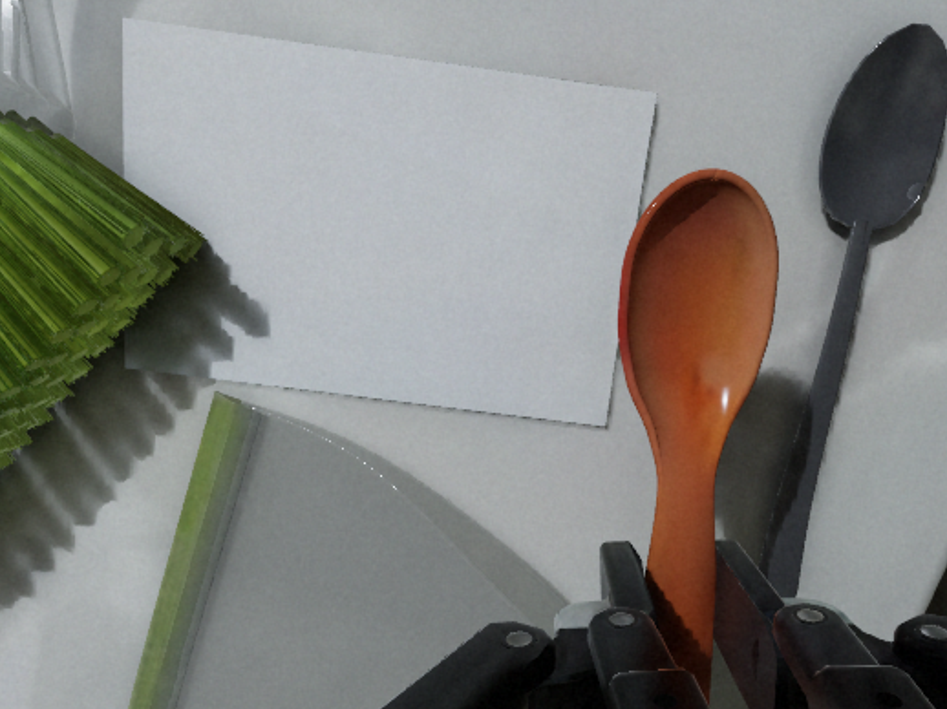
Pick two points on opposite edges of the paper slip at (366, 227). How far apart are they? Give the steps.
Actual span ≈ 9.9 cm
Endpoints: (343, 394), (390, 55)
Apparent span = √((390 - 343)² + (394 - 55)²) = 342 px
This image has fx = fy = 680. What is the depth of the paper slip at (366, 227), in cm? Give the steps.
Distance = focal length × actual span / apparent span = 680 × 9.9 / 342 = 19.7 cm
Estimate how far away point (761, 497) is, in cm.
22.6
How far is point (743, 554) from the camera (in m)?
0.153
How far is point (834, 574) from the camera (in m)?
0.233
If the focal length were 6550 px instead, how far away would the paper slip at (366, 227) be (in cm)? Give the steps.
Distance = focal length × actual span / apparent span = 6550 × 9.9 / 342 = 189.6 cm
